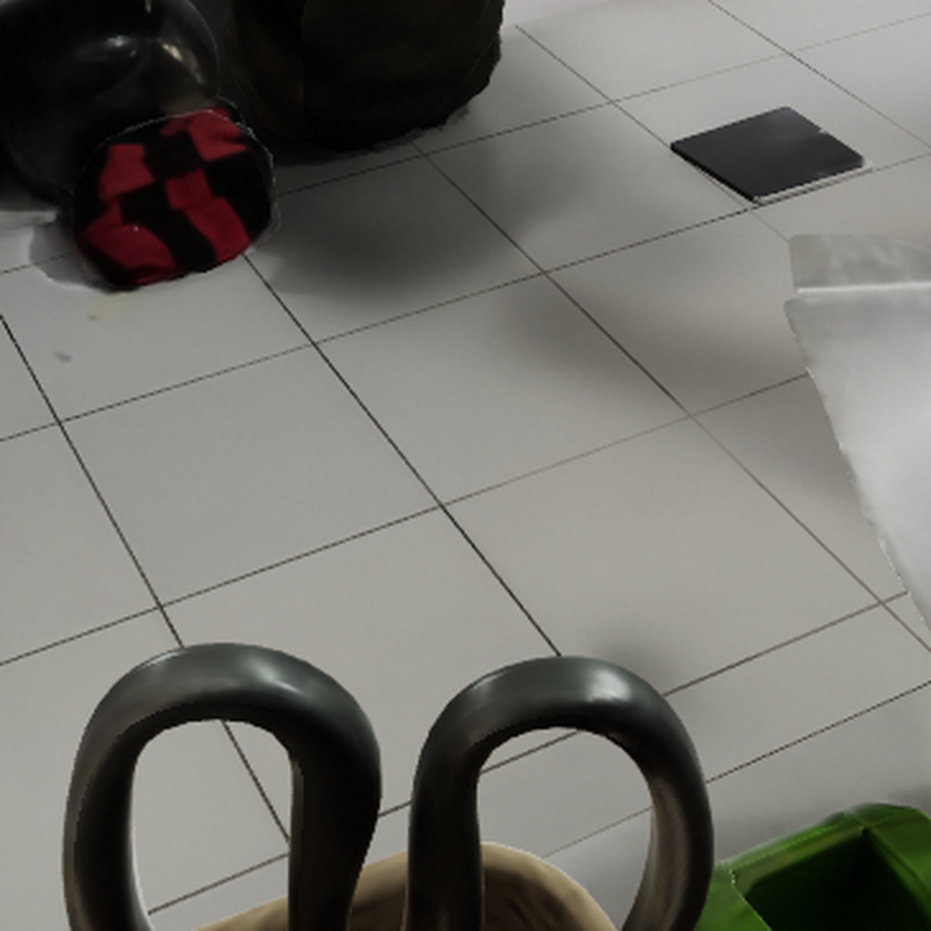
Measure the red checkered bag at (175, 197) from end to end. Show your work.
Actual size ≈ 24.9 cm
Opposite edges: (71, 223), (272, 173)
Size in the image = √((272 - 71)² + (223 - 173)²) = 207 px
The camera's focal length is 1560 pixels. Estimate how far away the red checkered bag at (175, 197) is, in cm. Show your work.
Distance = focal length · actual size / size in the image = 1560 · 24.9 / 207 = 187.7 cm
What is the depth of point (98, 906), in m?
0.206
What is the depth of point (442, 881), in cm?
20.3
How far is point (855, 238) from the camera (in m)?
0.382
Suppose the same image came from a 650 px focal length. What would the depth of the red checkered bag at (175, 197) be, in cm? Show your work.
Distance = focal length · actual size / size in the image = 650 · 24.9 / 207 = 78.2 cm
